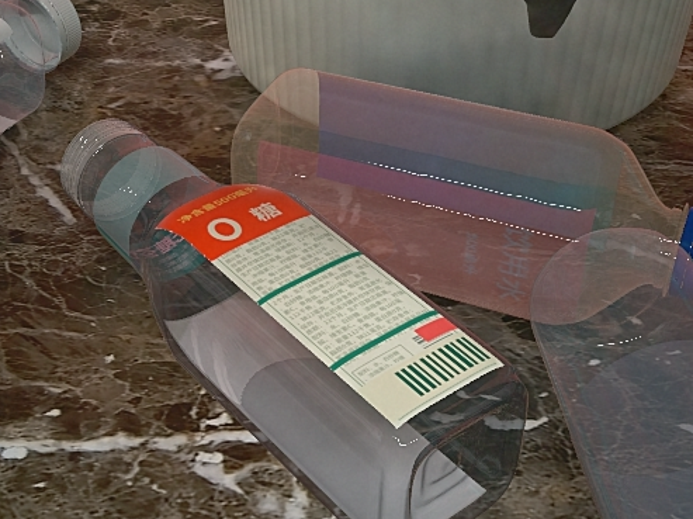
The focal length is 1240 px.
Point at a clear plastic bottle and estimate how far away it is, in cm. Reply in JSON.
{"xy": [368, 445], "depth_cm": 33.7}
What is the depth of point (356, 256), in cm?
39.0
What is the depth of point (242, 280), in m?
0.382
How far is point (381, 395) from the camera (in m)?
0.342
